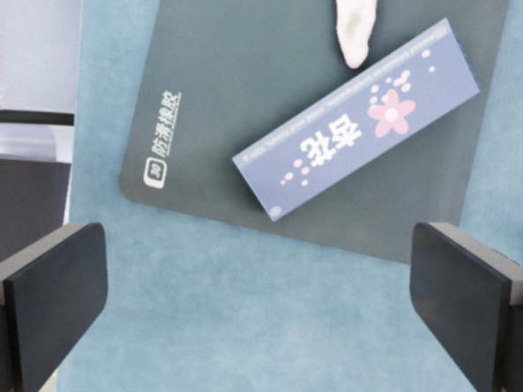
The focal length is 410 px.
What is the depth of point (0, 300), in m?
0.065
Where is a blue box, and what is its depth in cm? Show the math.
Position in the image: (438, 73)
Edge pixels: (252, 190), (464, 53)
Apparent size = √((464 - 252)² + (190 - 53)²) = 252 px
True size ≈ 16.0 cm
Depth = focal length × true size / apparent size = 410 × 16.0 / 252 = 26.0 cm
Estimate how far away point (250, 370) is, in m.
0.306
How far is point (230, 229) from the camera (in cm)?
30.6
